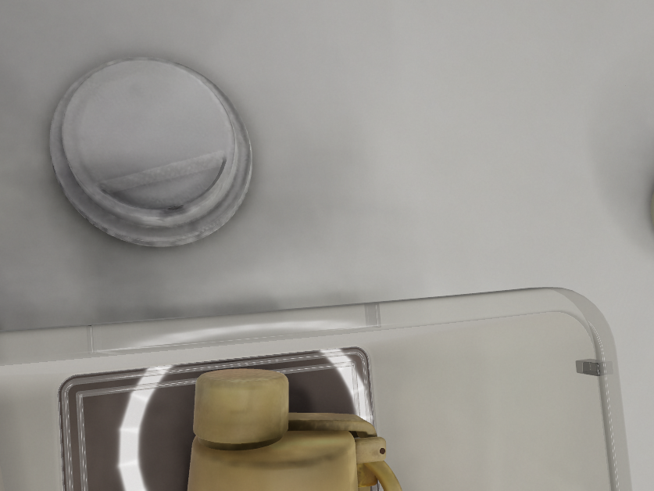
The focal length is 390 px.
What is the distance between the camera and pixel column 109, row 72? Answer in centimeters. 17.5 cm
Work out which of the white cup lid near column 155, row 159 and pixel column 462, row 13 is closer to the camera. the white cup lid near column 155, row 159
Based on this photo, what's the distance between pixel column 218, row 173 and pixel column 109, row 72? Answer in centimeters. 6.3 cm
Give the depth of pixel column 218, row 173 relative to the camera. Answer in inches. 7.3 in
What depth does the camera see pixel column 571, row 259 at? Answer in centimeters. 26.3 cm
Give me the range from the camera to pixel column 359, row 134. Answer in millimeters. 230 mm
